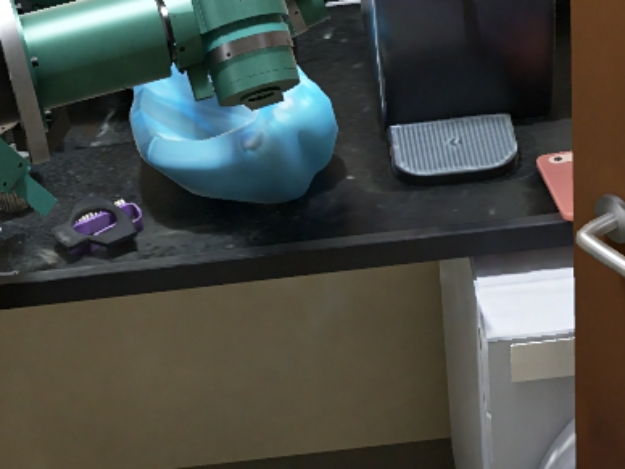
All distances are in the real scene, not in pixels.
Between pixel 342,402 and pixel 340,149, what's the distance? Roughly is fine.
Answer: about 0.9 metres
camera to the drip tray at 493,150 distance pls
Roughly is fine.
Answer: about 2.2 metres
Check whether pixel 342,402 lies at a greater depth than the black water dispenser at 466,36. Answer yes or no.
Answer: yes
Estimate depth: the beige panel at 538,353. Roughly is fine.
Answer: about 2.1 metres
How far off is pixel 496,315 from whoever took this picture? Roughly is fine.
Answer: about 2.1 metres
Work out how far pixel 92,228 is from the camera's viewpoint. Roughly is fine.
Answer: about 2.1 metres
